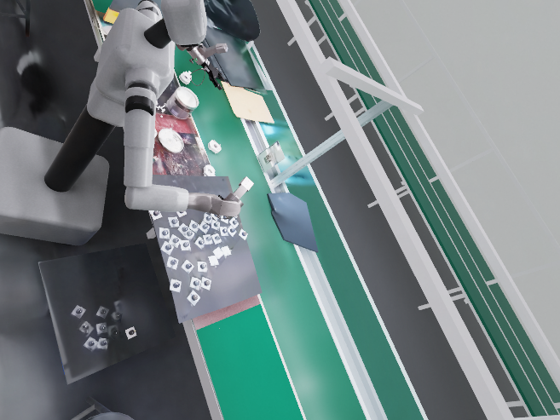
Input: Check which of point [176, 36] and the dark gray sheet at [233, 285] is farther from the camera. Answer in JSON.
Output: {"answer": "dark gray sheet at [233, 285]"}
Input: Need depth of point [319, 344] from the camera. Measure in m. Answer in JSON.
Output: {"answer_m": 1.77}
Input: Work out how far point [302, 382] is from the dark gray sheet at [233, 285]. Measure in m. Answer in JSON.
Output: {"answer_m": 0.55}
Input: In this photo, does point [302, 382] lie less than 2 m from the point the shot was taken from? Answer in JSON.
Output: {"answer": true}
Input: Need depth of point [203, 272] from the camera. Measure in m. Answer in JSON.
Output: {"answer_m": 1.40}
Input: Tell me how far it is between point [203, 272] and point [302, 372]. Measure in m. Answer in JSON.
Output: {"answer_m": 0.68}
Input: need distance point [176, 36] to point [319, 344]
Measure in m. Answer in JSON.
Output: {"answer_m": 1.51}
